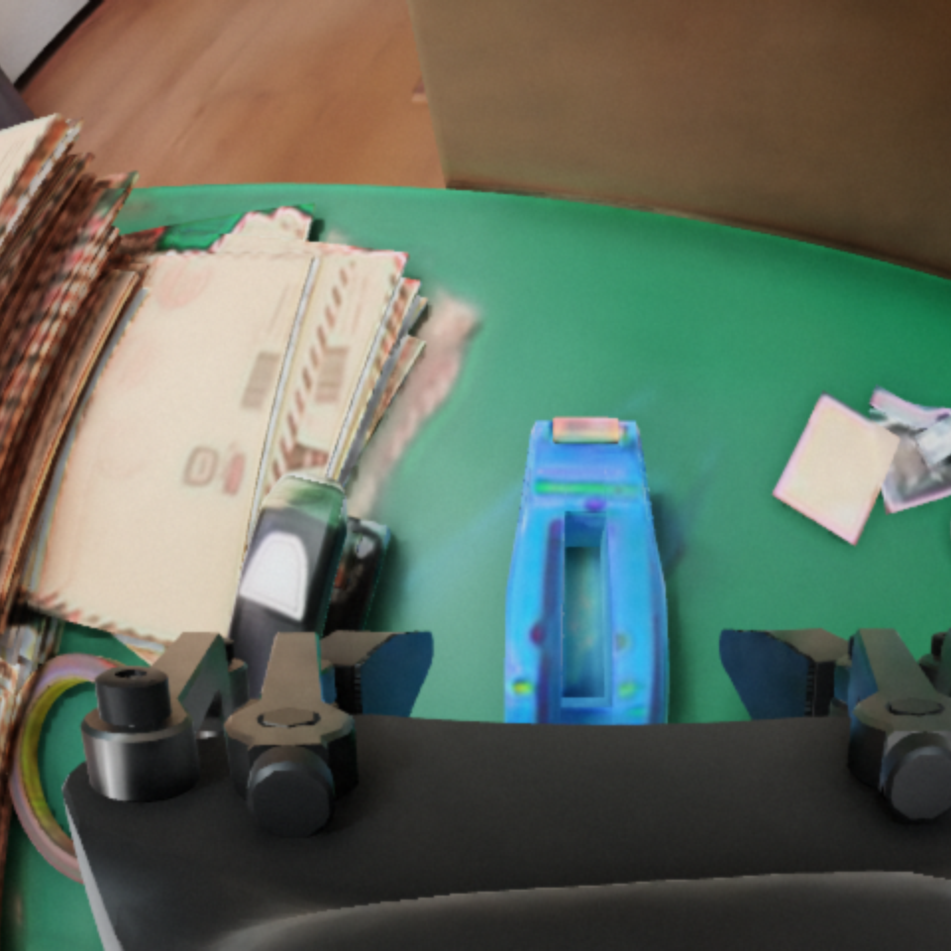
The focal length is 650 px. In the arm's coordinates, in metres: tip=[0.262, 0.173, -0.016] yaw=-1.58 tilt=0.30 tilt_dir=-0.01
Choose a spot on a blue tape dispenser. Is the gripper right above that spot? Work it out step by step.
Blue tape dispenser: at (585, 646)
Where the gripper would land: (572, 658)
Error right in the picture: about 0.005 m
Error up in the picture: about 0.004 m
Picture right, in the arm's axes = (cos(yaw), sin(yaw)) = (cos(-1.58), sin(-1.58)) = (-0.009, -1.000)
Picture up, in the arm's axes = (-sin(yaw), cos(yaw)) = (1.000, -0.009)
Move = error right * picture right + error up * picture up = 0.005 * (-0.009, -1.000) + 0.004 * (1.000, -0.009) = (0.004, -0.005) m
New position = tip + move = (0.262, 0.173) + (0.004, -0.005) = (0.266, 0.168) m
Length of the move = sqrt(0.004^2 + (-0.005)^2) = 0.006 m
Lined up (within 0.02 m)? 0.006 < 0.02, so yes
